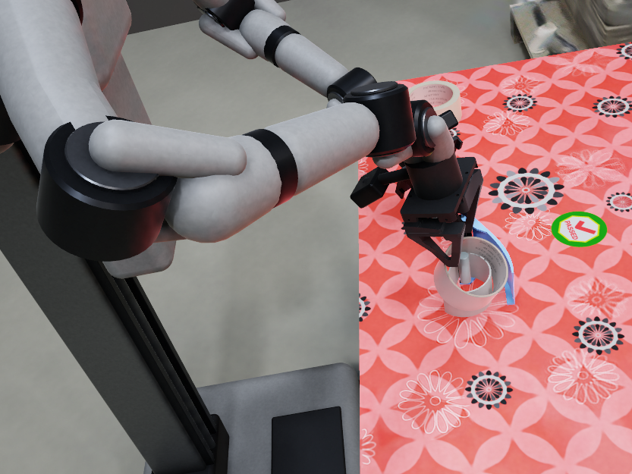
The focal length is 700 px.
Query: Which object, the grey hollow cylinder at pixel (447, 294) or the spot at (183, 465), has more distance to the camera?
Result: spot at (183, 465)
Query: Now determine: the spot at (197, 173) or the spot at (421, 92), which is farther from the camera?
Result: spot at (421, 92)
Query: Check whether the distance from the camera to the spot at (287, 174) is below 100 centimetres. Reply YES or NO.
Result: YES
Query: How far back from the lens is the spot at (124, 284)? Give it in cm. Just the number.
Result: 108.6
